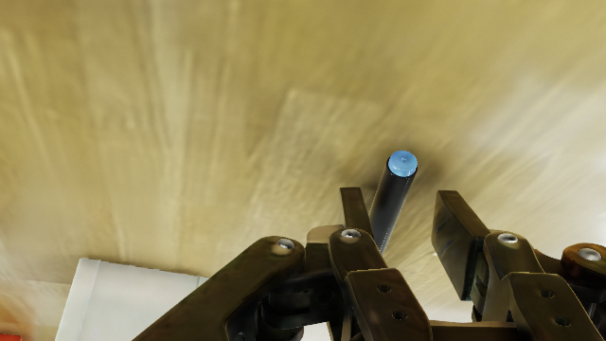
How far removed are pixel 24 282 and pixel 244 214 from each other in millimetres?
160

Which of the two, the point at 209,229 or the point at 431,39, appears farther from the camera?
the point at 209,229

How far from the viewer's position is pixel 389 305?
0.090m

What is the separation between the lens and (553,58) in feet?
0.387

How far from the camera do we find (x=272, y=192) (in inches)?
6.93

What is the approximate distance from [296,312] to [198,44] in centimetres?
7.3

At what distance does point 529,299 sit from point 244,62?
0.282 ft

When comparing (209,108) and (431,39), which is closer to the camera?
(431,39)

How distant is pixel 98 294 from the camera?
0.224 metres

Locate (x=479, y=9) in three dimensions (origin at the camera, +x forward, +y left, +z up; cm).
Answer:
(10.6, -4.0, 3.7)

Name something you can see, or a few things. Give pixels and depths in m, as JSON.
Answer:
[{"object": "black marker", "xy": [404, 171], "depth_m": 0.145}]

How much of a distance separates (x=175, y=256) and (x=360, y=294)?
155 millimetres

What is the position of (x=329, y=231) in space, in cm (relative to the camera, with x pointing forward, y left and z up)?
(13.9, -0.8, -1.8)

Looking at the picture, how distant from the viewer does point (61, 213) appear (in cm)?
19.4

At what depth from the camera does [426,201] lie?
0.179 meters

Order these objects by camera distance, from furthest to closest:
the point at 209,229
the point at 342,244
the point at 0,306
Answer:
the point at 0,306
the point at 209,229
the point at 342,244

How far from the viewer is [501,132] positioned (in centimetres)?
14.3

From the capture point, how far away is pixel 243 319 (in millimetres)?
99
